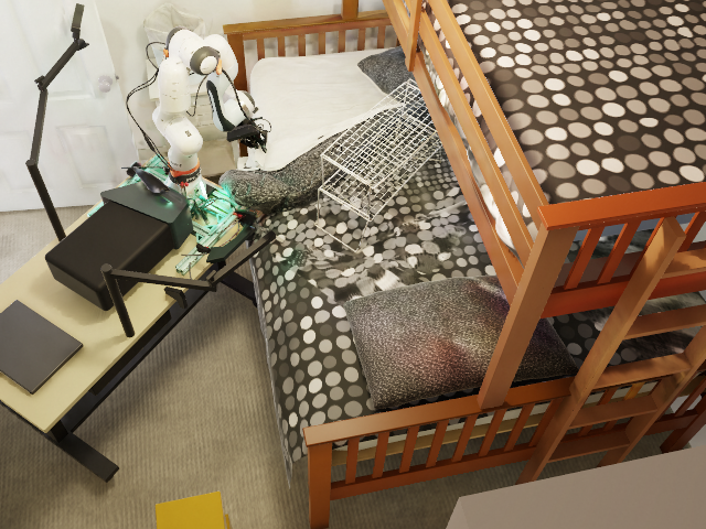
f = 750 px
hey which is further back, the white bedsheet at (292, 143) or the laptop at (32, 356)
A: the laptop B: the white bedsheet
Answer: B
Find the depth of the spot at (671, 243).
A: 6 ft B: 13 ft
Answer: A
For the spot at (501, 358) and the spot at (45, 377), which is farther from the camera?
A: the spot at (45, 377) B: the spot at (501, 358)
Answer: A
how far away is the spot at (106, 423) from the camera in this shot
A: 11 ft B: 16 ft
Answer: A
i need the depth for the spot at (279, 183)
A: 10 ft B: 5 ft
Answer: A
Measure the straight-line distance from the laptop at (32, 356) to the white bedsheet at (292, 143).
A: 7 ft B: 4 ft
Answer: B
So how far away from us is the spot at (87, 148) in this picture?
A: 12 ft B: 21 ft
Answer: A
